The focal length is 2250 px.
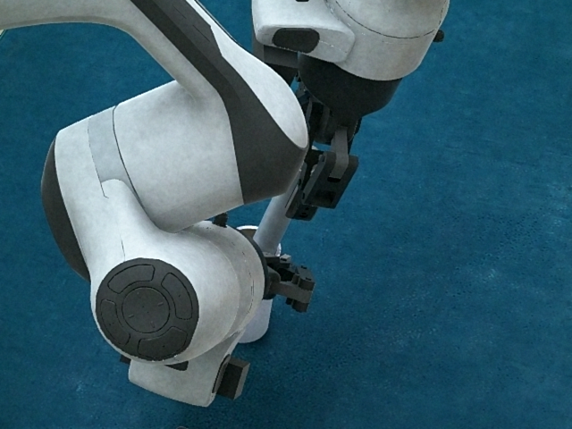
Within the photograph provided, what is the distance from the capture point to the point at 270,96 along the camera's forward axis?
148.8cm

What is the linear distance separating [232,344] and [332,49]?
8.88 inches

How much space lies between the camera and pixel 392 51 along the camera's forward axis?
1.556 metres

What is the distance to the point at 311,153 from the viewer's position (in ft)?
5.425

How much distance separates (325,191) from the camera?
1654 millimetres

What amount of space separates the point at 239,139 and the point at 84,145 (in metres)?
0.110

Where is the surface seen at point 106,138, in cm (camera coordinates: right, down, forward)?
(-12.0, -5.0, 150.2)

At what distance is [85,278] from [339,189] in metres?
0.214

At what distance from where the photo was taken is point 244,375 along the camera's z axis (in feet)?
5.432

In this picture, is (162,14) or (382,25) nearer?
(162,14)

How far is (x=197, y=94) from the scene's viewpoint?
1.461 m

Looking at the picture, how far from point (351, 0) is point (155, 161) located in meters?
0.179

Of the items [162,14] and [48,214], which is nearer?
[162,14]

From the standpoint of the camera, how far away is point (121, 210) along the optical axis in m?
1.485

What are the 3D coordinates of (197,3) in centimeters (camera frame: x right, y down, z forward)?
(-5.8, -13.8, 146.8)

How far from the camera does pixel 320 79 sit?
160.2cm

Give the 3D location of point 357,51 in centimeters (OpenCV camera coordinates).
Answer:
(5.0, -11.3, 155.8)

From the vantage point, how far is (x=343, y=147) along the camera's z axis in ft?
5.315

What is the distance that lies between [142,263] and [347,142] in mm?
236

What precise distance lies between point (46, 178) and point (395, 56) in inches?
10.07
